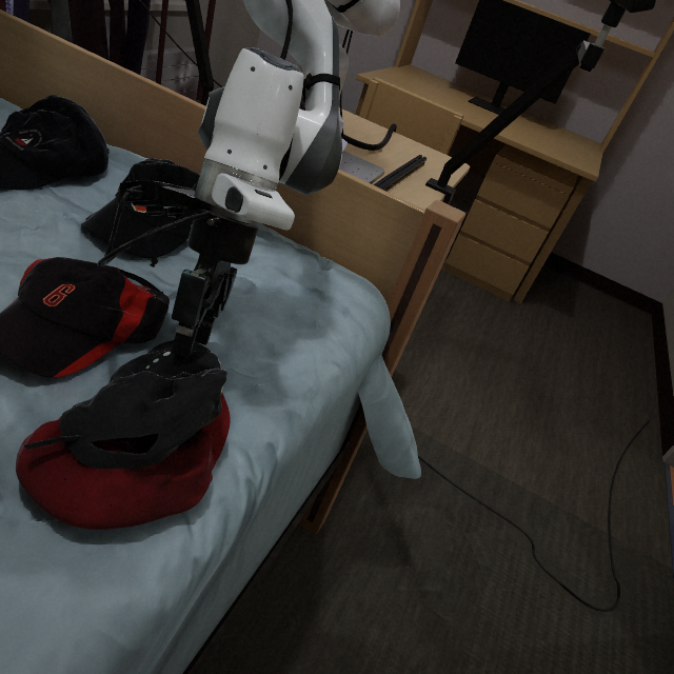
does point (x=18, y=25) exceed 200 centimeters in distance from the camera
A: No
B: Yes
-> A: No
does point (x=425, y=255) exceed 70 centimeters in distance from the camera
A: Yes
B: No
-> A: Yes
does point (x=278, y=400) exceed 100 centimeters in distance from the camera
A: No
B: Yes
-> A: No
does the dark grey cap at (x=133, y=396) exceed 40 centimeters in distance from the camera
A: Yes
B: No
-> A: Yes
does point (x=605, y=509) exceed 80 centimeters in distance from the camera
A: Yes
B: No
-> A: Yes
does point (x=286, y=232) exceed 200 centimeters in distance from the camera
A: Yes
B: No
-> B: No
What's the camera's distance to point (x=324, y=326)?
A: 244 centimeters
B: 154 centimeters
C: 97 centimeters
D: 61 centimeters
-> C: 97 centimeters
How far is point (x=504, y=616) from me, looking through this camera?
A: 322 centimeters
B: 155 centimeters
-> B: 155 centimeters
